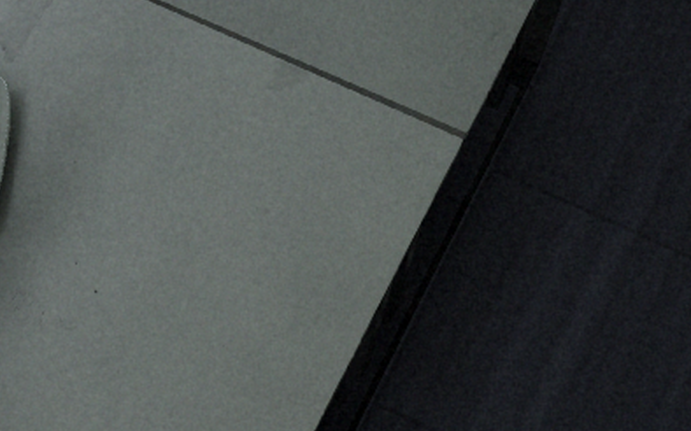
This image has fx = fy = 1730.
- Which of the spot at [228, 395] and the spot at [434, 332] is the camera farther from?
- the spot at [434, 332]
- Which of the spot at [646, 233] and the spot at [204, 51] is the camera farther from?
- the spot at [646, 233]
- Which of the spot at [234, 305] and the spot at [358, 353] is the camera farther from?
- the spot at [358, 353]
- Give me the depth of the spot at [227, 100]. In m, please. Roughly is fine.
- about 2.3 meters
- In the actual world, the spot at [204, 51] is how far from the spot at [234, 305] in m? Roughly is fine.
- about 0.4 meters
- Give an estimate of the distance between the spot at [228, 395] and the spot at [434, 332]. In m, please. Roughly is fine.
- about 0.9 meters
